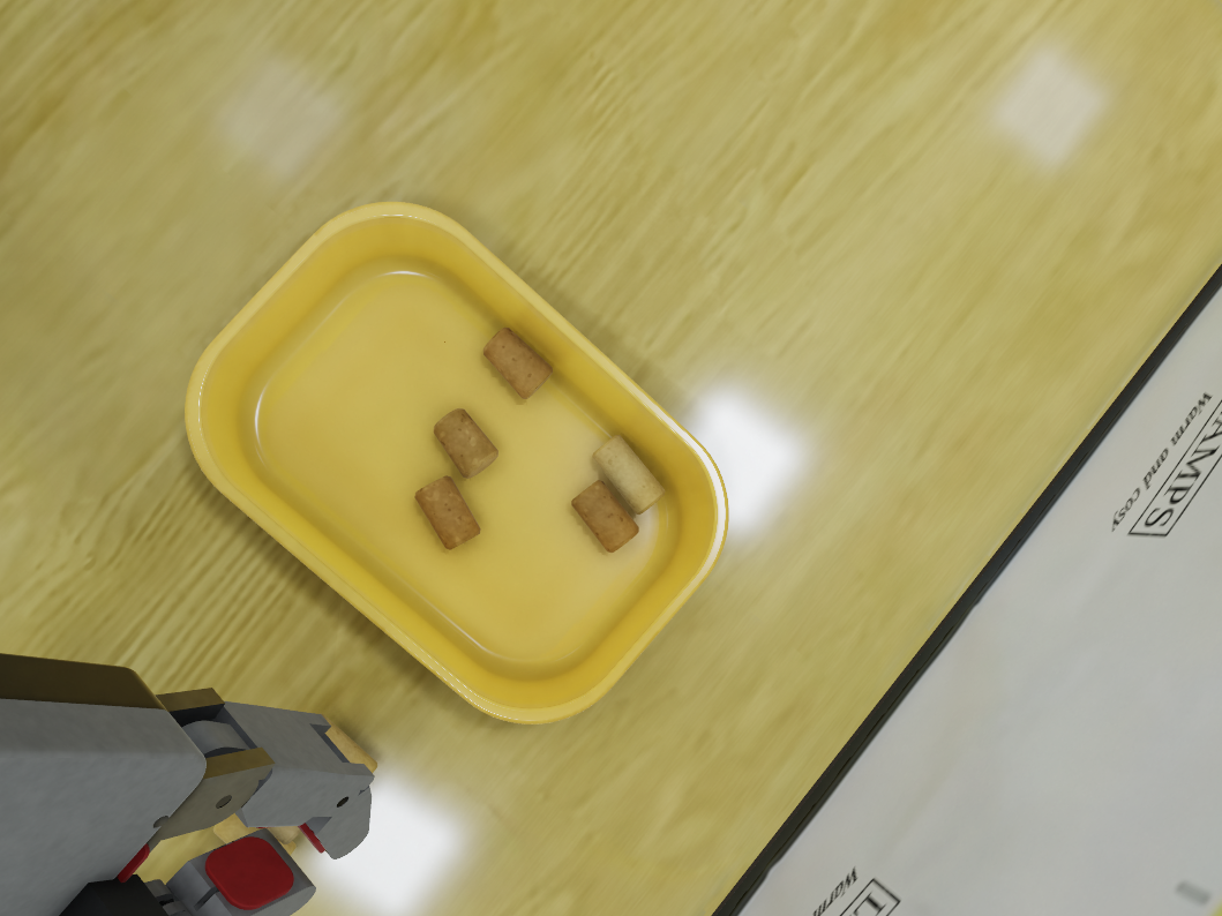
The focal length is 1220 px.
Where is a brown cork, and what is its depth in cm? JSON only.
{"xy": [594, 512], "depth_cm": 62.7}
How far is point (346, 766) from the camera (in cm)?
46.6
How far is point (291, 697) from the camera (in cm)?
62.5
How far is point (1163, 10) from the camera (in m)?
0.70
